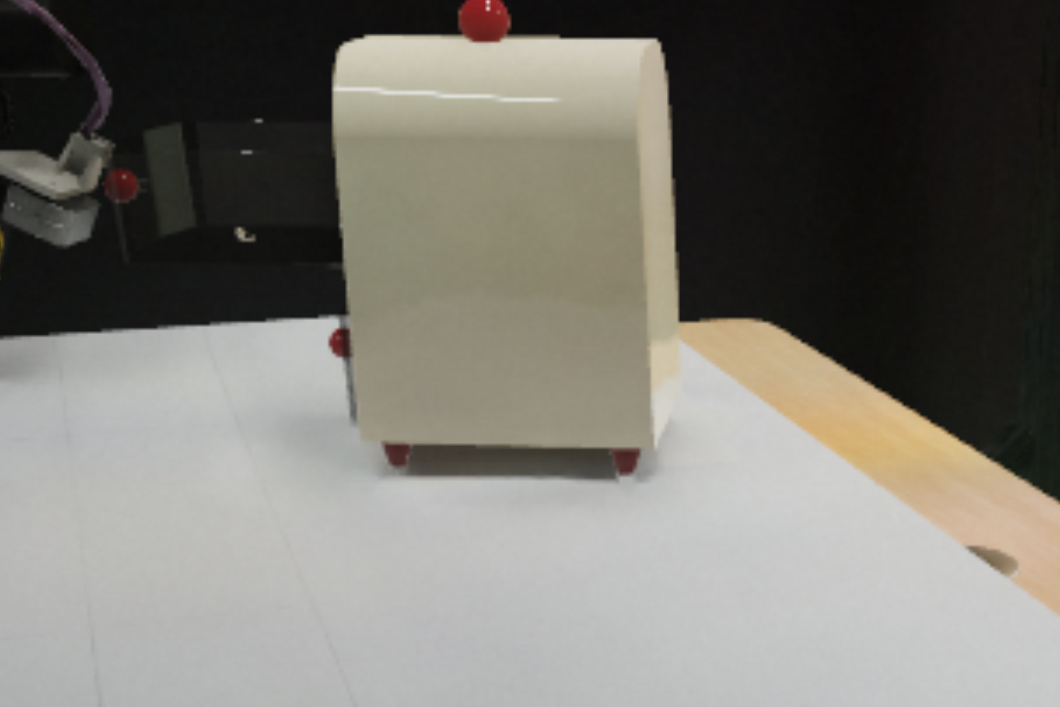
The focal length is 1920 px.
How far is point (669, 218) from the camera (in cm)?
105.2
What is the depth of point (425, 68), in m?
0.946
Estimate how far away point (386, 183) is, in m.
0.950
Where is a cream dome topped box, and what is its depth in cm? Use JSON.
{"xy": [481, 253], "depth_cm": 96.0}
